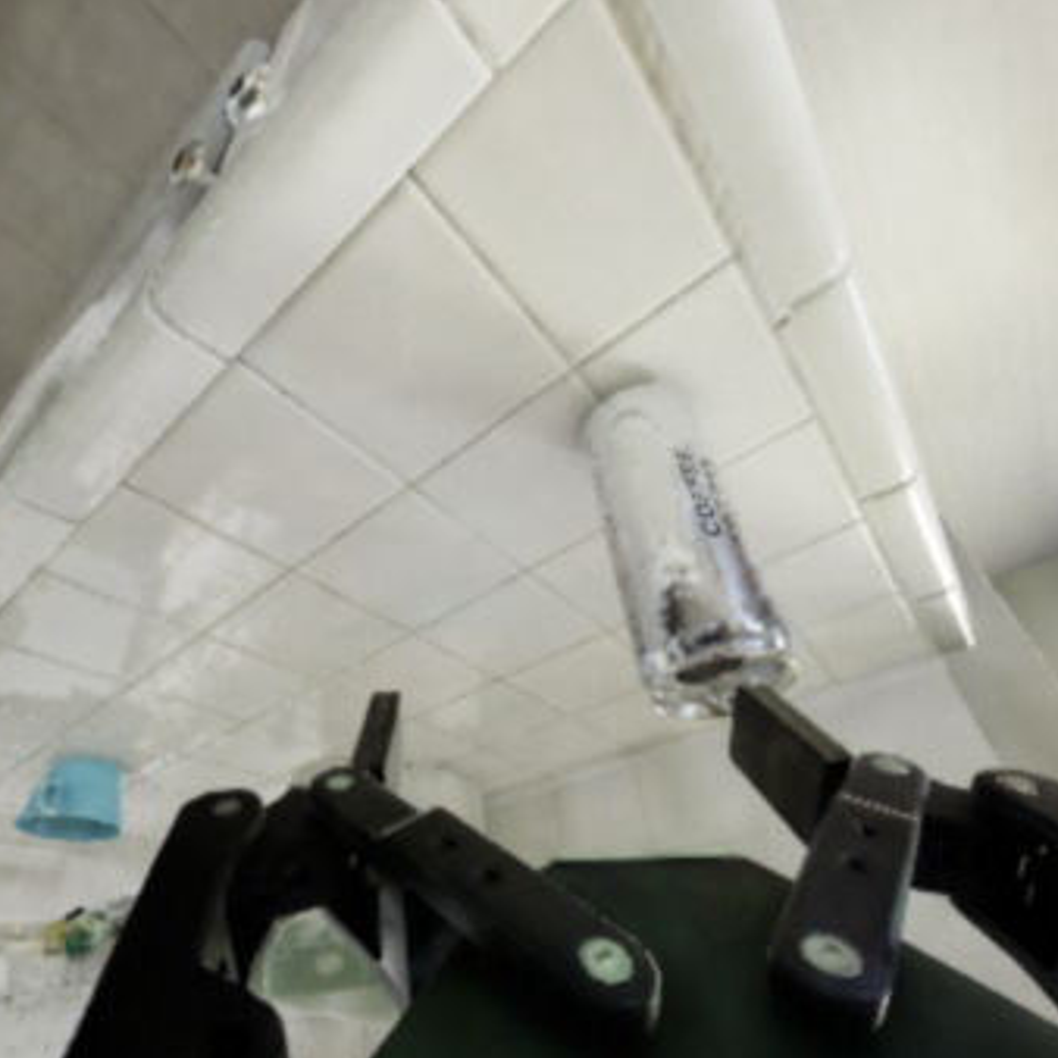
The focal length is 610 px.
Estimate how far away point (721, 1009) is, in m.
0.070
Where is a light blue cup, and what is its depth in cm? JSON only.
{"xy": [82, 793], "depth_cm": 61.4}
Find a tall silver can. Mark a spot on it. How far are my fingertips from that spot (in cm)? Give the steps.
Where the fingertips would meet: pixel (563, 702), depth ≈ 17.0 cm
Tall silver can: pixel (677, 593), depth ≈ 23.0 cm
Ahead = object depth − fingertip depth = 23.0 − 17.0 = 6.0 cm
Right of the fingertips ≈ 5.3 cm
Down from the fingertips ≈ -3.0 cm
Distance = √(ahead² + right² + down²) = √(6.0² + 5.3² + (-3.0)²) = 8.5 cm
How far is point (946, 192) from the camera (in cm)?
108.9
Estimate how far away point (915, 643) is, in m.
0.534
